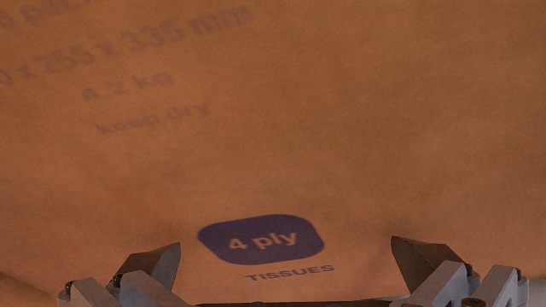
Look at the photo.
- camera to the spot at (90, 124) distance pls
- 15.7 centimeters
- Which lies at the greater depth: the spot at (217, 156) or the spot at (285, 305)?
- the spot at (217, 156)
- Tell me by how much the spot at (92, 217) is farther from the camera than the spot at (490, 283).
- 7.5 centimeters
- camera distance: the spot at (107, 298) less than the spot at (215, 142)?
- yes
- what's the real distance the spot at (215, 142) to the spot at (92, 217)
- 7.4 centimeters
